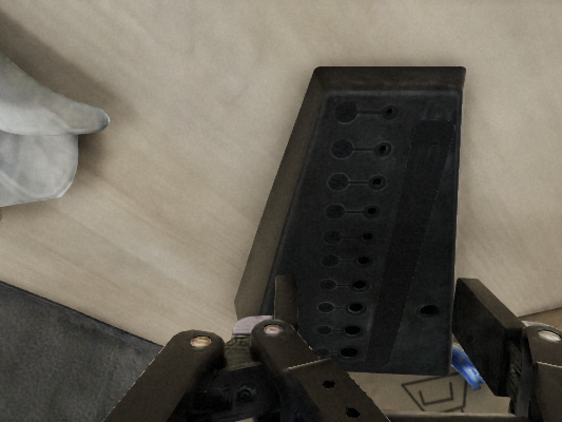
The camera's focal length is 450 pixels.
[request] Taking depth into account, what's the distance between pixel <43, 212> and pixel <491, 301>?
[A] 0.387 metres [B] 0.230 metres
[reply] [B]
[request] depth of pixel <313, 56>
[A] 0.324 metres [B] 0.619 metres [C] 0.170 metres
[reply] [C]
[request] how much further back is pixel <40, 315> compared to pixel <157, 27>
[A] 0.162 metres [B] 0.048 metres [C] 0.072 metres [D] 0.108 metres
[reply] [A]
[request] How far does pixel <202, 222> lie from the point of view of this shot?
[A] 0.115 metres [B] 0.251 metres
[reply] [B]
